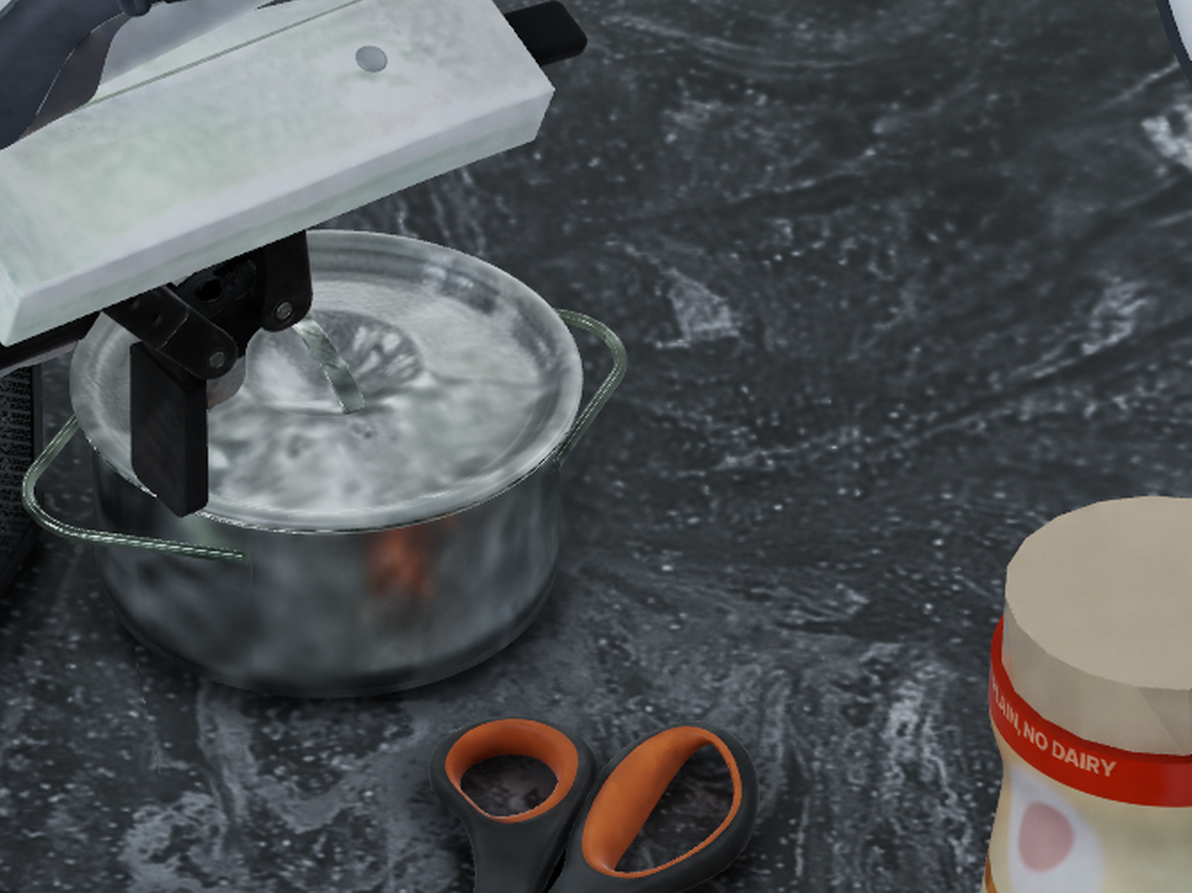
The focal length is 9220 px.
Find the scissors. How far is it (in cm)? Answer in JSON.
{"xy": [595, 836], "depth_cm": 214.4}
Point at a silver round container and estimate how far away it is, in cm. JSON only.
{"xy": [232, 602], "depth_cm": 219.2}
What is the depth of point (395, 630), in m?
2.193
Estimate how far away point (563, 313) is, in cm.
225.9
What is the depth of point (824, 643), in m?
2.220
